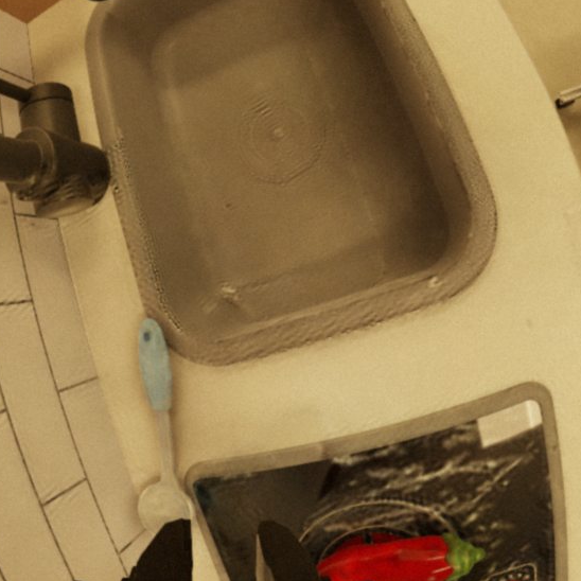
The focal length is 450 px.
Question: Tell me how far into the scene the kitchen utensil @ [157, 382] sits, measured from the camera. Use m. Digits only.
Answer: 0.224

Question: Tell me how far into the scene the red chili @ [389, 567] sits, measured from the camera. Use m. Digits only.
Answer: 0.188

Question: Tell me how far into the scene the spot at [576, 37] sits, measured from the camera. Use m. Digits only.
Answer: 0.732

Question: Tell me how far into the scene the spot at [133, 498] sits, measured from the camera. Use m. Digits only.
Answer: 0.242

